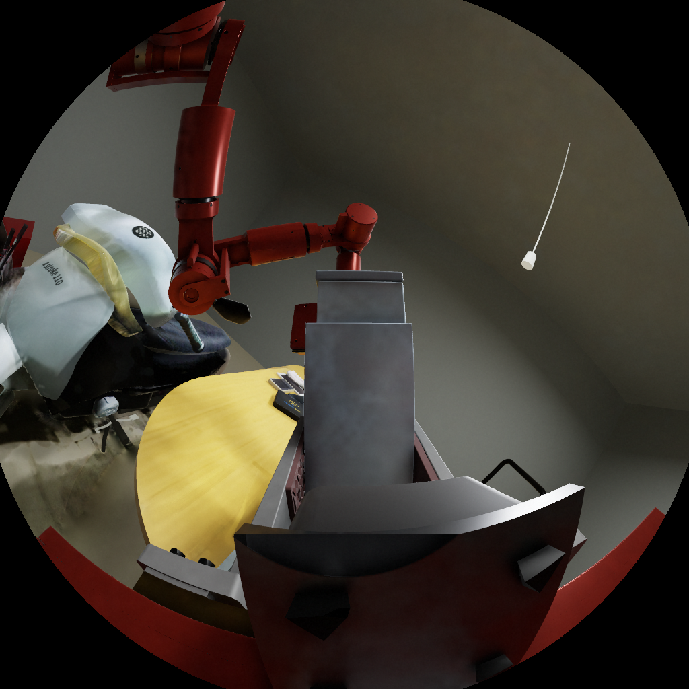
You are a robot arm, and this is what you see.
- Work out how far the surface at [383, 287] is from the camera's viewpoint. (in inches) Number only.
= 4.4
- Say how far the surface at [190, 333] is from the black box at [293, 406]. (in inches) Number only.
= 14.2
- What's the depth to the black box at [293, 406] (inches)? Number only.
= 27.9
